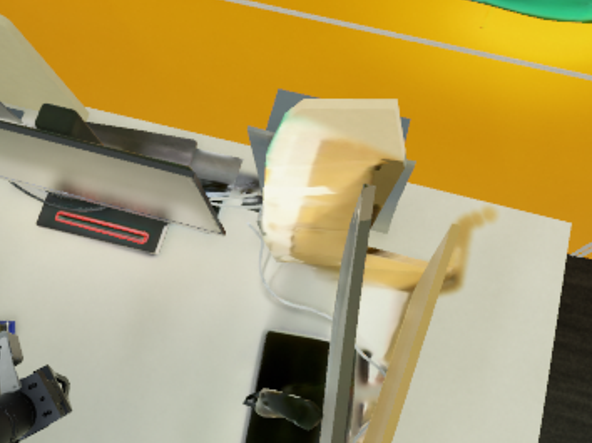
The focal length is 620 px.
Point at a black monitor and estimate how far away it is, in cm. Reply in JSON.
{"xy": [293, 378], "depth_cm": 105.7}
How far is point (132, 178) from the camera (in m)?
0.817
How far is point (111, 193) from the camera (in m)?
0.939
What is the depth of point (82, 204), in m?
1.142
